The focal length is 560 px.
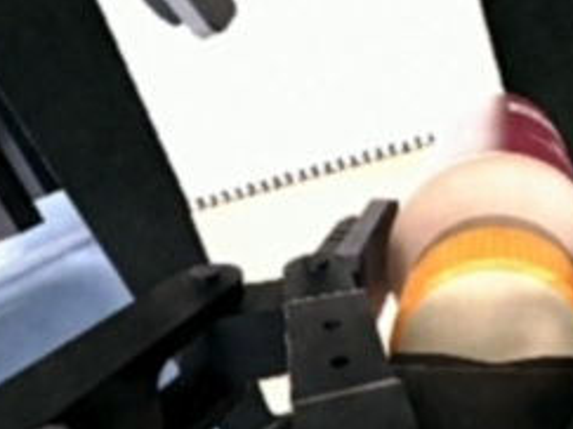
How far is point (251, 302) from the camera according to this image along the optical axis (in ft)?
0.387

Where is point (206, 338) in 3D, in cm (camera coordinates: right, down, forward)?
(-1.0, 2.1, 11.6)

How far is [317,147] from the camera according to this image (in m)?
0.367

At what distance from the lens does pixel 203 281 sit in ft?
0.381

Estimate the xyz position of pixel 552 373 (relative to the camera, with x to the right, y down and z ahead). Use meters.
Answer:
(0.038, 0.024, 0.077)

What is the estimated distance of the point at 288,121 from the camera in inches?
14.46

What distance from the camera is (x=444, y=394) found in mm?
78

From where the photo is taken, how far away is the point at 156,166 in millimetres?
417

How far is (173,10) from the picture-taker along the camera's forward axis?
0.564 ft

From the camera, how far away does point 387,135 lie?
0.348 metres

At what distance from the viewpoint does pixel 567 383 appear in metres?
0.074

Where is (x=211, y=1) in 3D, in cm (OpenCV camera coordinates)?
(-1.8, -6.1, 17.1)
